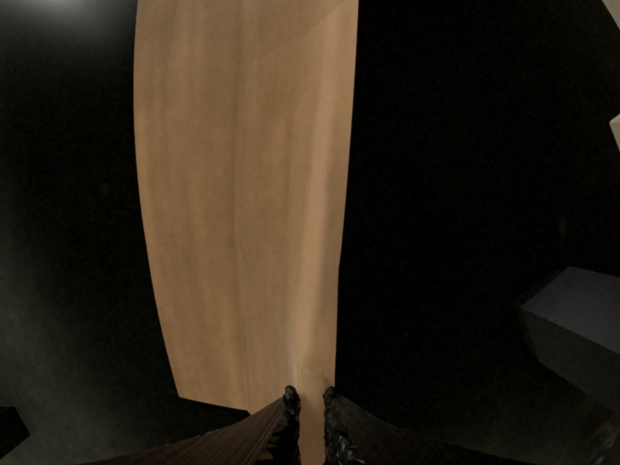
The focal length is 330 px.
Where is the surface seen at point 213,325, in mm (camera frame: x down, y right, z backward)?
(46, -48, -154)

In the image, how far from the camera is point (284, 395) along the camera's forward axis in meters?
0.063

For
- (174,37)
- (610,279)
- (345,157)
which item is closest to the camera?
(345,157)

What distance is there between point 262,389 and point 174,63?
0.560 feet

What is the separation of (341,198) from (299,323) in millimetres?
38

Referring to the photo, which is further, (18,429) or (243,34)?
(18,429)

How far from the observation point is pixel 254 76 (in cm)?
13.6

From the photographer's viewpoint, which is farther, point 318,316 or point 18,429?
point 18,429

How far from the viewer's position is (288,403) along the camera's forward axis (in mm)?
62

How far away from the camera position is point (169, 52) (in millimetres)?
151

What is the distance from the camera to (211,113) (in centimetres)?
14.8

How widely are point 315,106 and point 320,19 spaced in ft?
0.124

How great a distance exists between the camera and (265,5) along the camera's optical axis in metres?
0.128

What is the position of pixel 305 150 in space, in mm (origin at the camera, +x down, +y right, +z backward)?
(-27, -2, -106)

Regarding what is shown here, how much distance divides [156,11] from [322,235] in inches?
6.86

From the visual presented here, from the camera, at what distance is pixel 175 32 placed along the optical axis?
150 millimetres

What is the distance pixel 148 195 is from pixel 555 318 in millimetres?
214

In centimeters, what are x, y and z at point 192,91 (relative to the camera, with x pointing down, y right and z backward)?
(-7.2, -6.0, -14.9)

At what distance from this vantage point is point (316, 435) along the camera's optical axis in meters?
0.069

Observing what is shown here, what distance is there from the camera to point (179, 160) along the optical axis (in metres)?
0.153

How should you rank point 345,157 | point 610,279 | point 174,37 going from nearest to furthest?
point 345,157, point 610,279, point 174,37

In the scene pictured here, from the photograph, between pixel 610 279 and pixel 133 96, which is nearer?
pixel 610 279

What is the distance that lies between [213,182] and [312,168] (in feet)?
0.223
